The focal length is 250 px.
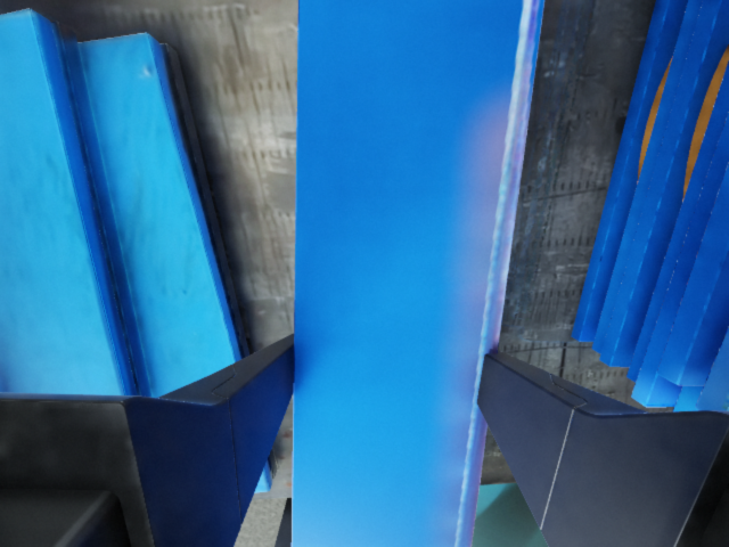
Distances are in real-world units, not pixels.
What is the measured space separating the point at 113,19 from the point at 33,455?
203mm

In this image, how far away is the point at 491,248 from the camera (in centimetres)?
8.0

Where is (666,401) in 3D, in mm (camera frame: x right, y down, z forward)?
(149, 63, 125)

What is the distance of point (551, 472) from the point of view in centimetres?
6.2

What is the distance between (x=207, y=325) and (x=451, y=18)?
178 millimetres

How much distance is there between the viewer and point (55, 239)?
0.417 ft

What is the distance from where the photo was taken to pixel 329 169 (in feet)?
0.25

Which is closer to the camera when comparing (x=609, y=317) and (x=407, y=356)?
(x=407, y=356)

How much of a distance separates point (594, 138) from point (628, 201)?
1.64 inches

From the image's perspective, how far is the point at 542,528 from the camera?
65 millimetres

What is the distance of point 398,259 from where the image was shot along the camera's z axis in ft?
0.27

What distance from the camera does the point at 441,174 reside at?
7.5 cm

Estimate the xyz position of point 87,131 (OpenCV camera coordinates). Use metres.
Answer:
(-0.136, -0.070, 0.125)

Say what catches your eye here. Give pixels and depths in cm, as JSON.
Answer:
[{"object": "blue strip", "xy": [699, 84], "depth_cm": 11.3}, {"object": "blue rectangular slab", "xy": [156, 186], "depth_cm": 13.5}]

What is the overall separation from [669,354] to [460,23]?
137 mm

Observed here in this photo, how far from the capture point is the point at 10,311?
0.14m

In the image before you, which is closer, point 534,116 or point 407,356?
point 407,356

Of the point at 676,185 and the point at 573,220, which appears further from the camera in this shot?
the point at 573,220
